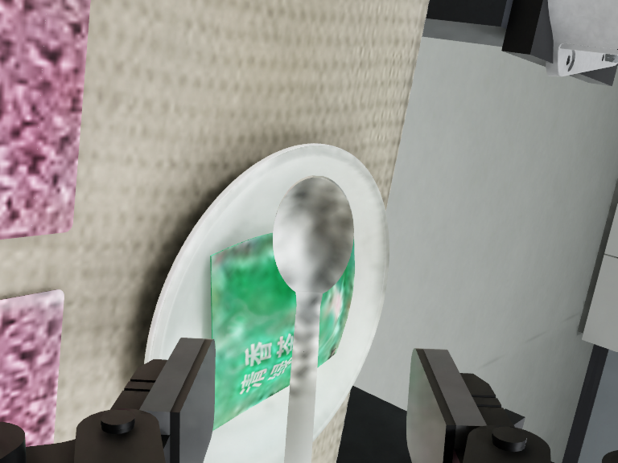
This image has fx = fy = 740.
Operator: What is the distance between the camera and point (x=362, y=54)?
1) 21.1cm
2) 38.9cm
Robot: 2
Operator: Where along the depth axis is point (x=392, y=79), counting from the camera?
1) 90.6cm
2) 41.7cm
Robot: 2
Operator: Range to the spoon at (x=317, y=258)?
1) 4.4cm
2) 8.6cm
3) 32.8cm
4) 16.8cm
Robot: 4
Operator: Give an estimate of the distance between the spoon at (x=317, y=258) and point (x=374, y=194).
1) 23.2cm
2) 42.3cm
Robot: 1
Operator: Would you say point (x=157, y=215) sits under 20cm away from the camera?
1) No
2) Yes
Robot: 1
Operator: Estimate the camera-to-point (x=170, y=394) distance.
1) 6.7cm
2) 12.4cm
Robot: 2
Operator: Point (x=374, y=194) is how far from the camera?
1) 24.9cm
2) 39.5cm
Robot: 2
